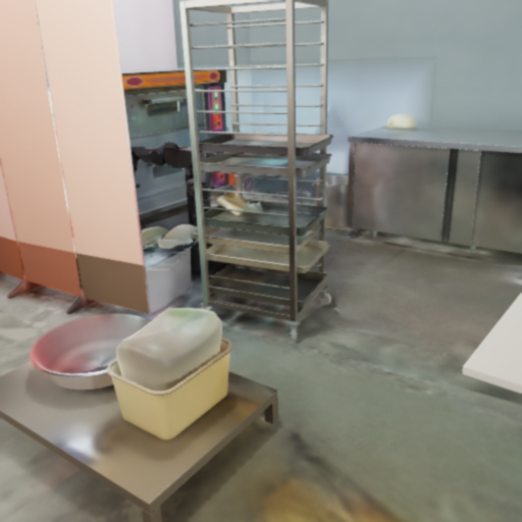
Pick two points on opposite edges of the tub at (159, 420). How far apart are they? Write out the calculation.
Actual size ≈ 40.0 cm
Edges: (119, 404), (228, 381)
Size in pixels = √((228 - 119)² + (404 - 381)²) = 111 px
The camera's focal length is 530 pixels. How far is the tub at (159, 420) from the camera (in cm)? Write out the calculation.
Distance = focal length · actual size / size in pixels = 530 · 40.0 / 111 = 191.0 cm
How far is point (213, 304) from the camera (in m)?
2.838
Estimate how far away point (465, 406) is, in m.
2.149
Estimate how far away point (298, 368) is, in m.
2.447
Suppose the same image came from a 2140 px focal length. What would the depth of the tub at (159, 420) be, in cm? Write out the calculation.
Distance = focal length · actual size / size in pixels = 2140 · 40.0 / 111 = 771.2 cm
